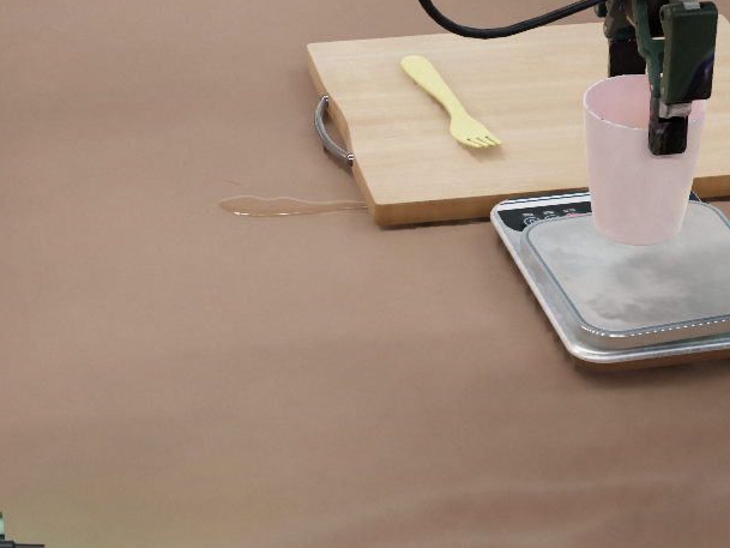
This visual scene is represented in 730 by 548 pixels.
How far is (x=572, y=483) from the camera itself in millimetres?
1360

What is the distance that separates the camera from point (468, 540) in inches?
51.69

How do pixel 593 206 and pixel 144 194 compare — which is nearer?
pixel 593 206

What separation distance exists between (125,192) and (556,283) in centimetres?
33.0

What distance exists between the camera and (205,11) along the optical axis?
75.04 inches

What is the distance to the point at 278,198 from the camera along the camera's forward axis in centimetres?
164.0

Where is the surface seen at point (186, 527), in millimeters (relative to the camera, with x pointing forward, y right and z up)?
(1319, -98, -139)

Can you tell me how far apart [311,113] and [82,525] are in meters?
0.520

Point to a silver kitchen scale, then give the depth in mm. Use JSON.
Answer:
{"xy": [713, 265], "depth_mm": 1509}

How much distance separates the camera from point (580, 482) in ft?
4.466

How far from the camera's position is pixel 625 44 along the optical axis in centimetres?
146.9

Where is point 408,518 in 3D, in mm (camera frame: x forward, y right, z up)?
(1329, 24, -136)

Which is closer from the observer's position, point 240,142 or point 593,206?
point 593,206

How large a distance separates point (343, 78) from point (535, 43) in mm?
160

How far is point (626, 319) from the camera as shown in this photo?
1.454 meters

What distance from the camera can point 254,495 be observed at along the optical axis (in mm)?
1345

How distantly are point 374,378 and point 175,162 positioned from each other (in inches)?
12.10

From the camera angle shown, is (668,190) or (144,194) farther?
(144,194)

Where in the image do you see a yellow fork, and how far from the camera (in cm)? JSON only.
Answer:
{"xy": [421, 66], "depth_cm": 177.1}
